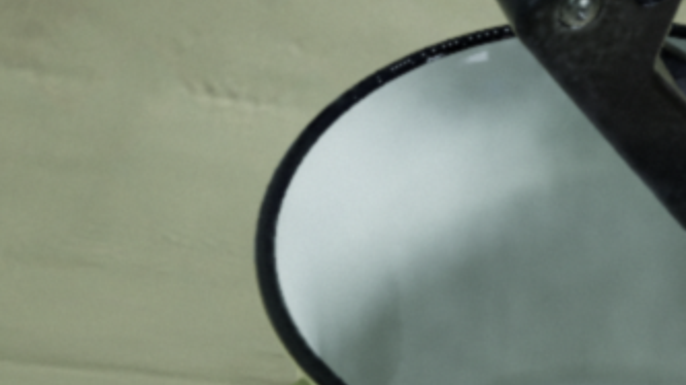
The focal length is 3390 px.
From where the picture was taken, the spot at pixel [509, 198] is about fifty-three centimetres away.
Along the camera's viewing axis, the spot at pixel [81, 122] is sixty-six centimetres out.
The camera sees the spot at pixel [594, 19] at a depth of forty-four centimetres.
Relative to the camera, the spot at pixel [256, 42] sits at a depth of sixty-seven centimetres.
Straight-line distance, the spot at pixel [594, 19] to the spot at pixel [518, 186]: nine centimetres.
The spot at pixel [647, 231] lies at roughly fifty-four centimetres from the camera.
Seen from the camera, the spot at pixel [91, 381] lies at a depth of sixty-one centimetres.
